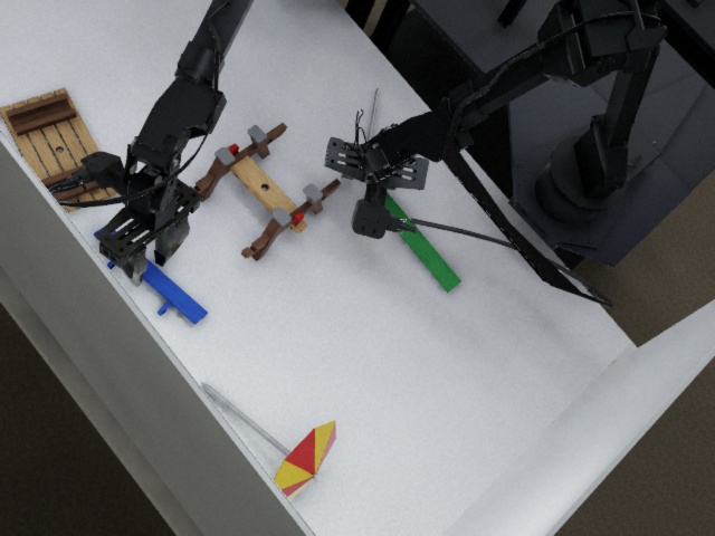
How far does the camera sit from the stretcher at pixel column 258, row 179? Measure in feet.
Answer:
about 4.0 feet
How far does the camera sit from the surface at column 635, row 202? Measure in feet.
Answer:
about 4.3 feet
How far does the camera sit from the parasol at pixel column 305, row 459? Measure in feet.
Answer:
about 3.4 feet
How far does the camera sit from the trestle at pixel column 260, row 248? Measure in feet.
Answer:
about 3.9 feet
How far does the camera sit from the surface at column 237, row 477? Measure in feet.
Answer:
about 2.3 feet
